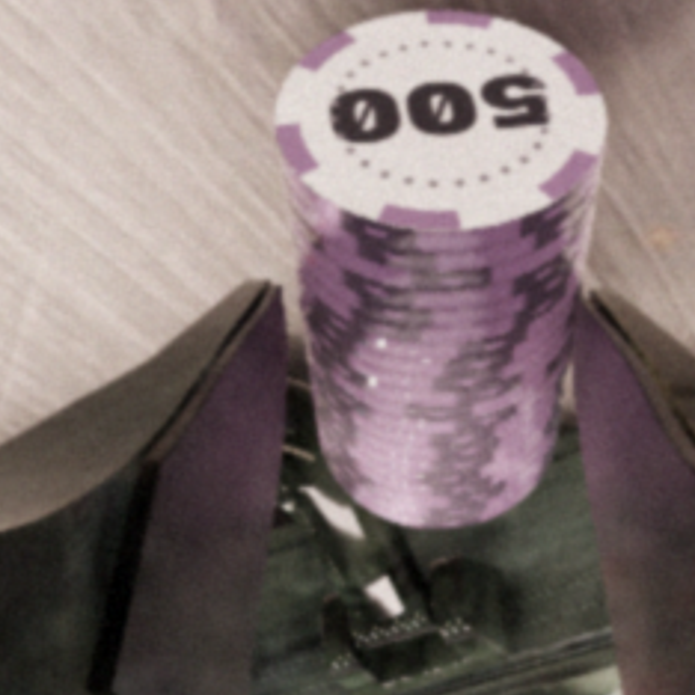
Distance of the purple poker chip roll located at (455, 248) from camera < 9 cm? No.
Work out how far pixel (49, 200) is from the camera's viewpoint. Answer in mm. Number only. 179
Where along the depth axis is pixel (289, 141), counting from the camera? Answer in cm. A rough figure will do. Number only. 12
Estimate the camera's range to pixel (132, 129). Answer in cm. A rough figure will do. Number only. 17
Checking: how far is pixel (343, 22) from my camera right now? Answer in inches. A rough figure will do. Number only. 6
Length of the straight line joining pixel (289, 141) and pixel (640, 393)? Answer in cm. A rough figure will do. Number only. 5
